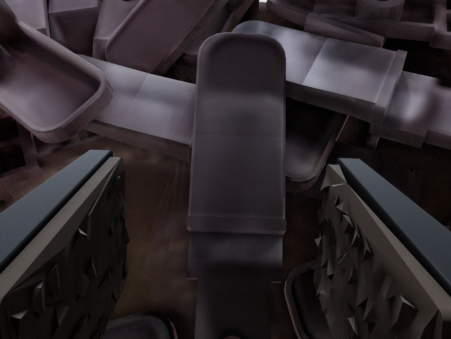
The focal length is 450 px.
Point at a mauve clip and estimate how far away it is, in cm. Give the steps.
Position in the image: (240, 148)
Edge pixels: (236, 32), (236, 336)
Apparent size = 336 - 32 = 304 px
Real size: about 6.6 cm
Depth = focal length * real size / apparent size = 450 * 6.6 / 304 = 9.8 cm
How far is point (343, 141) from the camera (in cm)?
12.8
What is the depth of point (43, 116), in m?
0.099
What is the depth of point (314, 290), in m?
0.108
